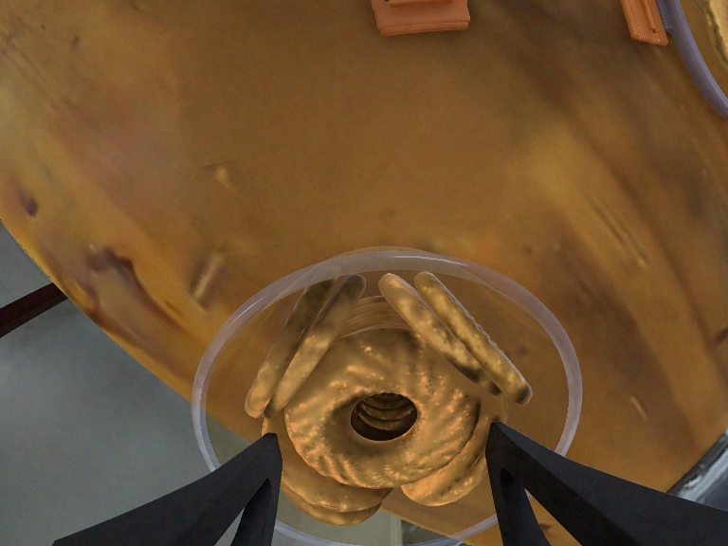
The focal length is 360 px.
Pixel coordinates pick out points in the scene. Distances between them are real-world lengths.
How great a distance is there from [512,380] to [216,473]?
0.08m

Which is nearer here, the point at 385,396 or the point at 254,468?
the point at 254,468

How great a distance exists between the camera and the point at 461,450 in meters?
0.11

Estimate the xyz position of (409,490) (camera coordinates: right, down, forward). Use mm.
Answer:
(17, 82, 121)

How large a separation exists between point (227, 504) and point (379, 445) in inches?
2.31

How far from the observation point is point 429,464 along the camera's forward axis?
0.11 meters

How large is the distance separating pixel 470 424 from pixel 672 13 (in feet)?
0.66

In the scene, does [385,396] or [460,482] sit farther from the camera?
[385,396]

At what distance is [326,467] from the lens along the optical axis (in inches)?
4.26

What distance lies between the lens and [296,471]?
4.32 inches

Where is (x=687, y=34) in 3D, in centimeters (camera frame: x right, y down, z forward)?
(14.8, -10.9, 9.3)

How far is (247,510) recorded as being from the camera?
84mm

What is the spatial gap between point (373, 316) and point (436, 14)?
0.11 meters

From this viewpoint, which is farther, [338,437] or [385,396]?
[385,396]

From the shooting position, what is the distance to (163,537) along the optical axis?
4.2cm

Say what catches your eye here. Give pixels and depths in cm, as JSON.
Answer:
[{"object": "ring biscuit", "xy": [457, 314], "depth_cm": 9.4}]

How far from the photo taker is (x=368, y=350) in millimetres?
98

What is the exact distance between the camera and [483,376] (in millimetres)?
90
